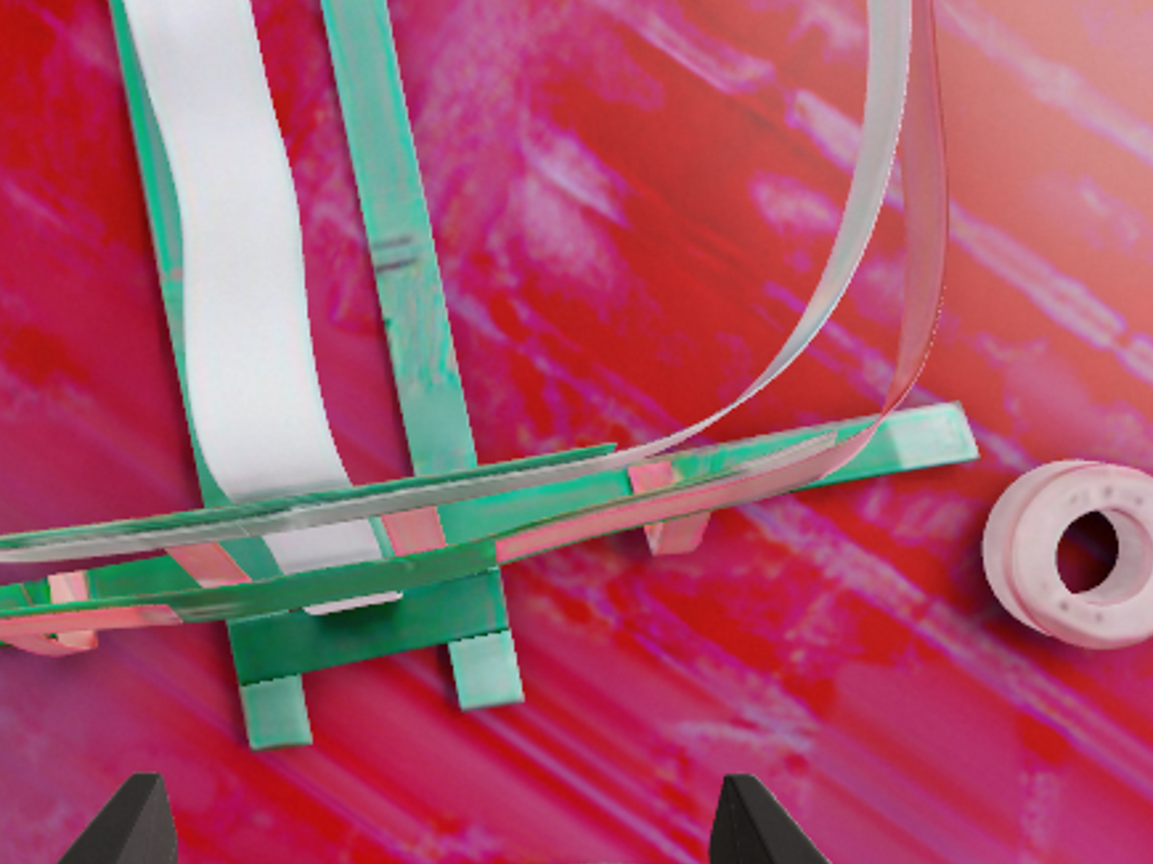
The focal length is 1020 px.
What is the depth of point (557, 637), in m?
0.248
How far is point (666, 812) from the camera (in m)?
0.249
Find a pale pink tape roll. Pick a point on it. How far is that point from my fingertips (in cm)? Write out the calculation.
Where the fingertips would meet: pixel (443, 808), depth ~ 11.1 cm
Pale pink tape roll: pixel (1093, 618), depth ~ 23.2 cm
Forward = object depth - fingertip depth = 23.2 - 11.1 = 12.1 cm
Right of the fingertips ~ 14.8 cm
Down from the fingertips ~ 0.4 cm
Total distance = sqrt(forward**2 + right**2 + down**2) = sqrt(12.1**2 + 14.8**2 + 0.4**2) = 19.1 cm
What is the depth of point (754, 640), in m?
0.247
